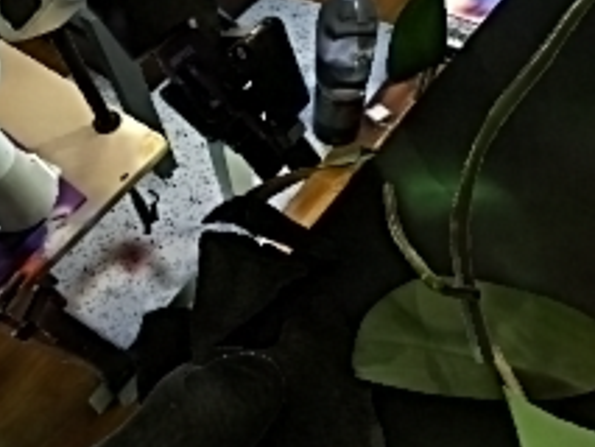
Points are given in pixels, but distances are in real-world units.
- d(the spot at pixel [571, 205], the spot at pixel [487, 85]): 8.9 cm.
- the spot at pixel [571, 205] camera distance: 26.2 cm.
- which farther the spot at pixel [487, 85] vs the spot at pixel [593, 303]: The spot at pixel [487, 85].
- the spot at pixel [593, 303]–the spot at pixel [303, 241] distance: 12.9 cm.
